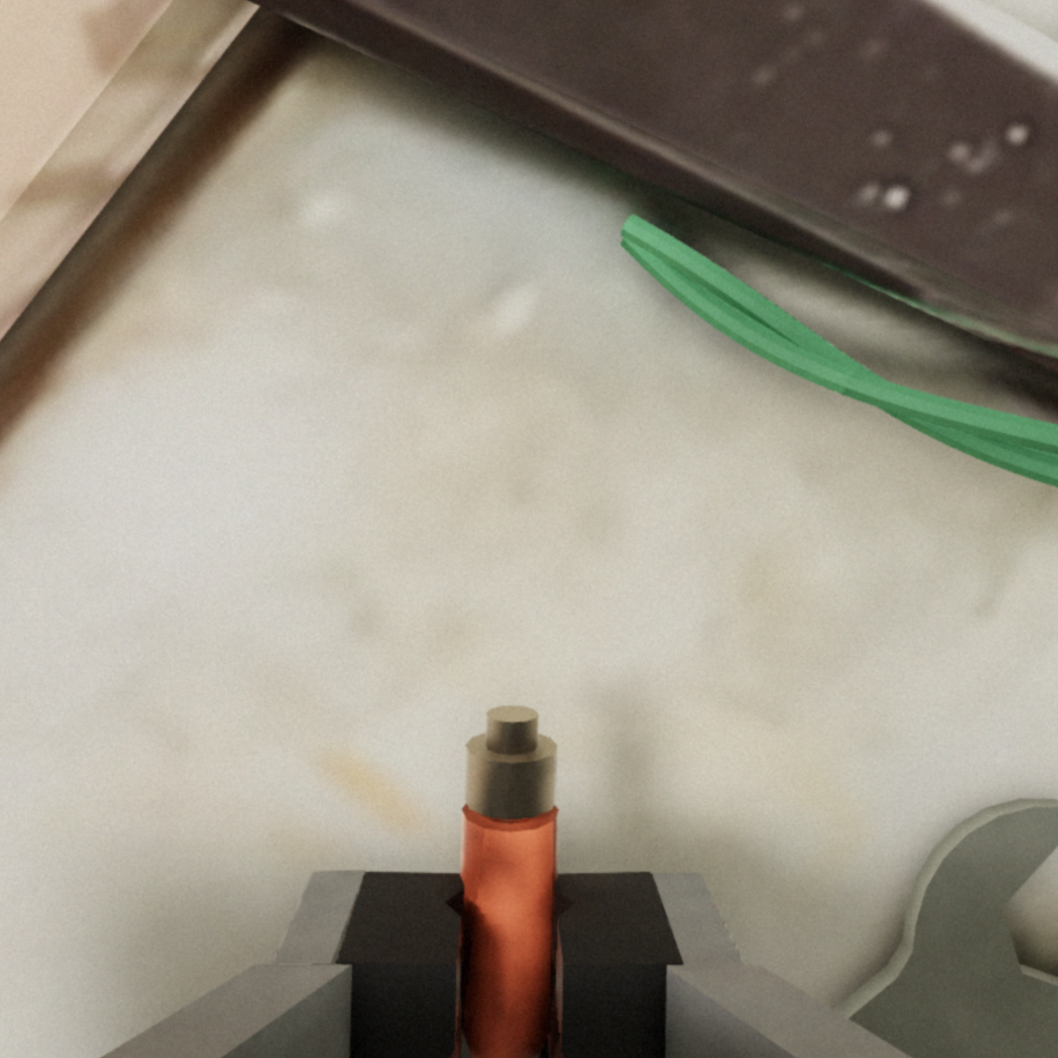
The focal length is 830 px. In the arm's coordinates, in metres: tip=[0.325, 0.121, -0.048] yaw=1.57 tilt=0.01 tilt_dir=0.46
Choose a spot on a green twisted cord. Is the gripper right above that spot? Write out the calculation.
Green twisted cord: at (736, 315)
Where the gripper would land: (505, 776)
Gap right in the picture ≈ 0.030 m
Gap up in the picture ≈ 0.068 m
Picture right, in the arm's axes = (cos(yaw), sin(yaw)) = (cos(1.57), sin(1.57)) = (0.001, 1.000)
Picture up, in the arm's axes = (-sin(yaw), cos(yaw)) = (-1.000, 0.001)
Move = gap right · picture right + gap up · picture up = 0.030 · (0.001, 1.000) + 0.068 · (-1.000, 0.001) = (-0.068, 0.030) m
New position = tip + move = (0.325, 0.121) + (-0.068, 0.030) = (0.257, 0.151) m
Distance to move = √((-0.068)² + 0.030²) = 0.074 m
Lined up (within 0.02 m)? 0.074 ≥ 0.02, so no
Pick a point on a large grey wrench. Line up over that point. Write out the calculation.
Large grey wrench: at (948, 1010)
Where the gripper would land: (505, 776)
Gap right in the picture ≈ 0.065 m
Gap up in the picture ≈ -0.032 m
Picture right, in the arm's axes = (cos(yaw), sin(yaw)) = (cos(1.57), sin(1.57)) = (0.001, 1.000)
Picture up, in the arm's axes = (-sin(yaw), cos(yaw)) = (-1.000, 0.001)
Move = gap right · picture right + gap up · picture up = 0.065 · (0.001, 1.000) + (-0.032) · (-1.000, 0.001) = (0.032, 0.065) m
New position = tip + move = (0.325, 0.121) + (0.032, 0.065) = (0.357, 0.186) m
Distance to move = √(0.032² + 0.065²) = 0.072 m
Lined up before the move (within 0.02 m)? 0.072 ≥ 0.02, so no
